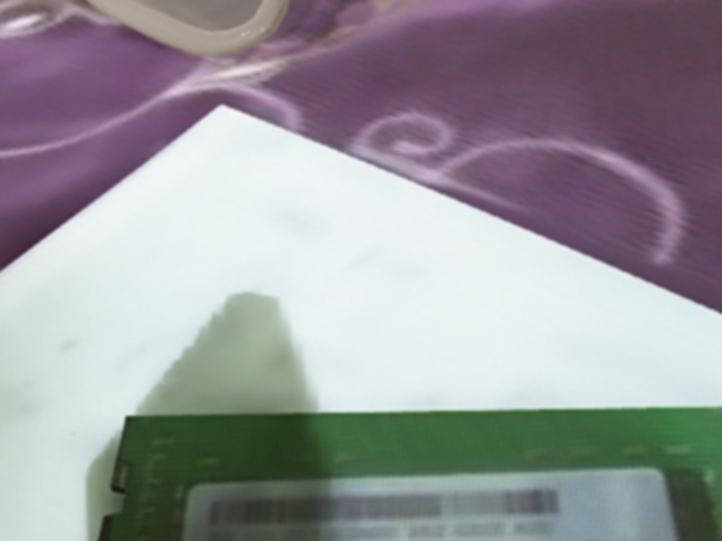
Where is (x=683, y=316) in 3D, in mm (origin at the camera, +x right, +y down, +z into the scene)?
(41, 6, 136)

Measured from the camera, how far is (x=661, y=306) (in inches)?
5.42

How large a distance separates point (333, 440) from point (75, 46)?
0.112 m

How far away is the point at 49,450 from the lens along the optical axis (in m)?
0.126

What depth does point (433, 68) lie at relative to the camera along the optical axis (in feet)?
0.623

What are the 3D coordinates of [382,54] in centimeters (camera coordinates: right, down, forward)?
(0.4, -3.8, 19.4)

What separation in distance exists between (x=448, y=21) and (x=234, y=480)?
112 millimetres

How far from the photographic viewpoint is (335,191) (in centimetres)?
15.9

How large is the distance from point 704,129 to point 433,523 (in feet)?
0.308

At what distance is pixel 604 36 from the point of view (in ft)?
0.643

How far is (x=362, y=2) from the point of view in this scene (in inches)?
8.16

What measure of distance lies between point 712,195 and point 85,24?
0.119 m

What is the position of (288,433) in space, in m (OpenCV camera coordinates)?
(-0.008, 0.018, 0.122)

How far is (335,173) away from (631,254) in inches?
1.76

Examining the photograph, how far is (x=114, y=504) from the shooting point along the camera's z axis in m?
0.119

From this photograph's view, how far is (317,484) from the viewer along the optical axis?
0.383ft

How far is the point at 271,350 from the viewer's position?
136mm

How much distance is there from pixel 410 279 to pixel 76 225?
50 millimetres
